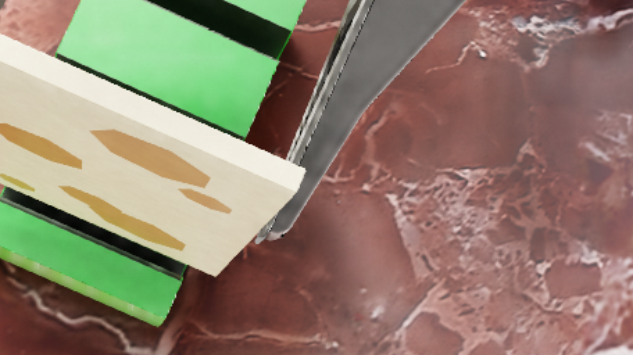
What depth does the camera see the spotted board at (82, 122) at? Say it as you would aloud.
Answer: two hundred sixty-one millimetres
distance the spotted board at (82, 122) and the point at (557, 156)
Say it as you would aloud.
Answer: two hundred forty-two millimetres
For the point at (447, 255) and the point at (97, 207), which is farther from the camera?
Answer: the point at (447, 255)
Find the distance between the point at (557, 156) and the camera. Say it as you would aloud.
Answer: four hundred sixty-four millimetres
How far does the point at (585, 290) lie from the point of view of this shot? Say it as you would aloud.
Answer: four hundred fifty-seven millimetres
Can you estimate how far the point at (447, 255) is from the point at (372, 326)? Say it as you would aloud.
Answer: thirty-six millimetres
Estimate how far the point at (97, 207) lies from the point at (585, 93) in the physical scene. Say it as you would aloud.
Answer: two hundred millimetres
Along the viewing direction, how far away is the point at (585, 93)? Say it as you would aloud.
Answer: four hundred seventy millimetres
